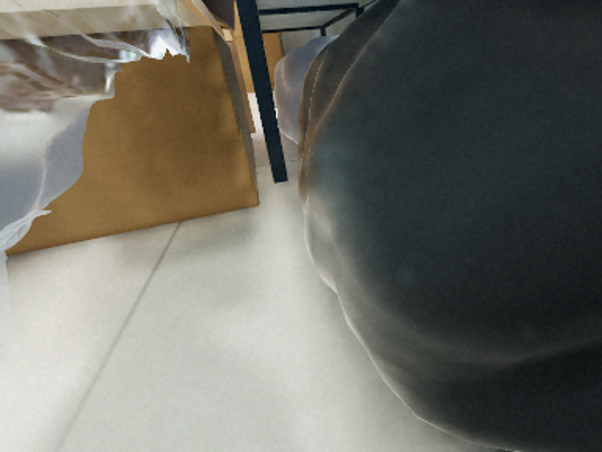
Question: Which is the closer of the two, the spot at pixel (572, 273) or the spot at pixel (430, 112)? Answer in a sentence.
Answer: The nearer one is the spot at pixel (572, 273).

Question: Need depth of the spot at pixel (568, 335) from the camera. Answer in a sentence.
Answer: I'd estimate 2.2 in.

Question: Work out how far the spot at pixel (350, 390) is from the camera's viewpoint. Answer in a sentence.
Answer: The spot at pixel (350, 390) sits about 6.5 in away.

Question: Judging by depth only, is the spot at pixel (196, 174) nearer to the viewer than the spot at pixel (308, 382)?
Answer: No.

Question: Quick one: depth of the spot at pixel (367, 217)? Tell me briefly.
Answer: Maybe 3.3 in.

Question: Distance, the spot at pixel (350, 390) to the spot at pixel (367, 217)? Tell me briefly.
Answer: 5.2 in or so.

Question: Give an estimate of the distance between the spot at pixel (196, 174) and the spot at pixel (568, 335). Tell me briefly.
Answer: Approximately 14.9 in.

